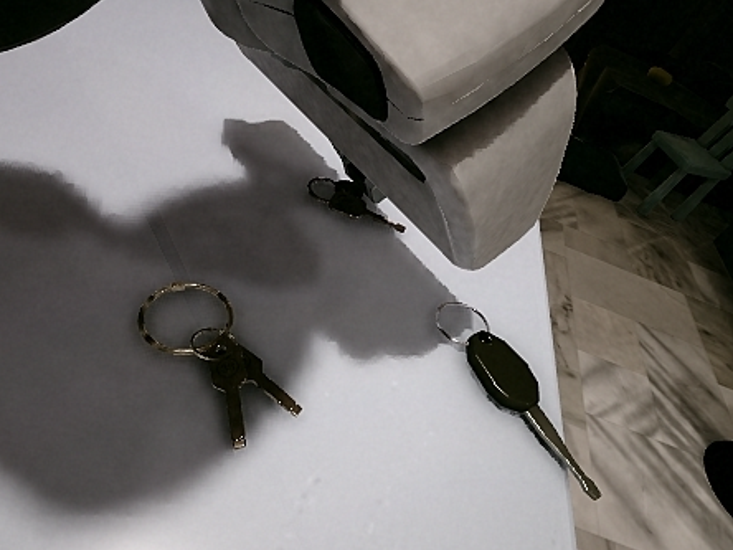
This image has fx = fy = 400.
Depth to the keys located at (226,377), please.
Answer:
16.0 cm, roughly.
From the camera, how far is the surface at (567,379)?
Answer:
122.9 cm, roughly.
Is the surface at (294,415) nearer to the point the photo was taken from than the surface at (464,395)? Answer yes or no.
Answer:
Yes
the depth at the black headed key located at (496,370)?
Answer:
Close to 19.6 cm.
